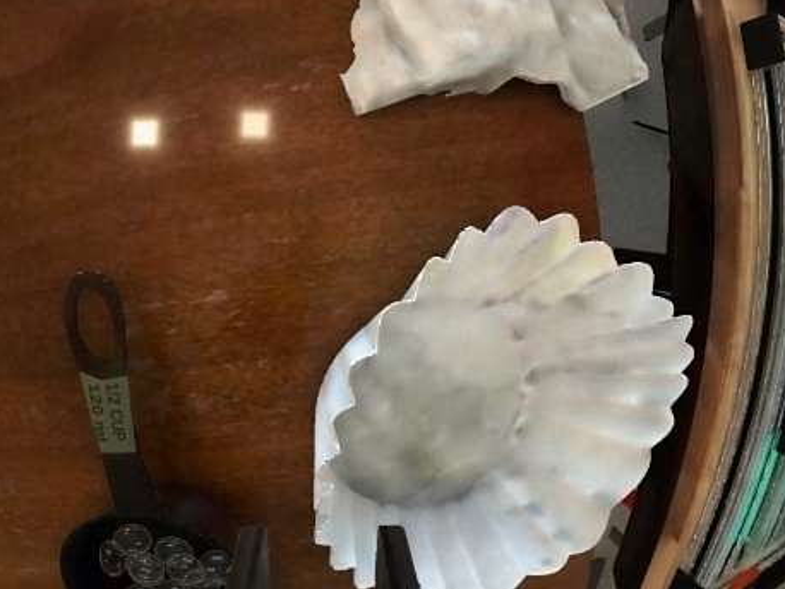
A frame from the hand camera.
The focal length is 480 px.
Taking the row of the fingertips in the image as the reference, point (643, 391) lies above it.
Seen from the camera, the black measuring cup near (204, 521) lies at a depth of 153mm.
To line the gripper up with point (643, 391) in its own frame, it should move 131mm right and 15mm up.
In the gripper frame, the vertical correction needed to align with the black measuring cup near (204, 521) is 28mm down.
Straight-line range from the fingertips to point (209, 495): 97mm.
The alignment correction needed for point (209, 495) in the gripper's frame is 49mm left and 36mm down.
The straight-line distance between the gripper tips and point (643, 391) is 142mm.
